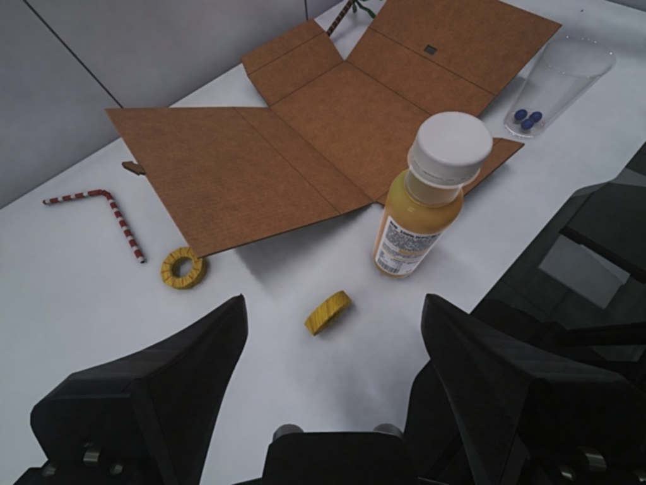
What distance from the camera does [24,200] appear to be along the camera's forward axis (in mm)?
394

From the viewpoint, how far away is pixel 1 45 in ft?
0.965

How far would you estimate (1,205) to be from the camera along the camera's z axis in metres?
0.388

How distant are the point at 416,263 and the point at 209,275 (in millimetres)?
247

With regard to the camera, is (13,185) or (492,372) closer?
(492,372)

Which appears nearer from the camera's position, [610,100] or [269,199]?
[269,199]

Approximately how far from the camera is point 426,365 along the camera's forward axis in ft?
2.423

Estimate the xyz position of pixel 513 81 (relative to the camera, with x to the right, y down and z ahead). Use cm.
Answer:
(31.0, -26.2, 40.6)

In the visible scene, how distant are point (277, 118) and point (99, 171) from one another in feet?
0.992

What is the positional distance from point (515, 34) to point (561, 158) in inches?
7.17

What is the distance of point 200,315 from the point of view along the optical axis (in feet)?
0.969

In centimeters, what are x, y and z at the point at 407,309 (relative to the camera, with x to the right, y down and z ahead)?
(9.5, 7.5, 27.8)

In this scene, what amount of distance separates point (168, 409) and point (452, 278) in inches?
11.49

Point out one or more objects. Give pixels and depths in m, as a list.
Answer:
- palm tree [343, 11]: 0.465 m
- ring [197, 275]: 0.301 m
- box [378, 113]: 0.399 m
- transparent cup [573, 63]: 0.311 m
- orange juice bottle [414, 237]: 0.190 m
- straw [119, 219]: 0.353 m

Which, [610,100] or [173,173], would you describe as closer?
[173,173]

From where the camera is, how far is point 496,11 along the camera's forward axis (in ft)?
1.160

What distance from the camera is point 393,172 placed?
350 millimetres

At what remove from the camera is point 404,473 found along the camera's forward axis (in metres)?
0.030
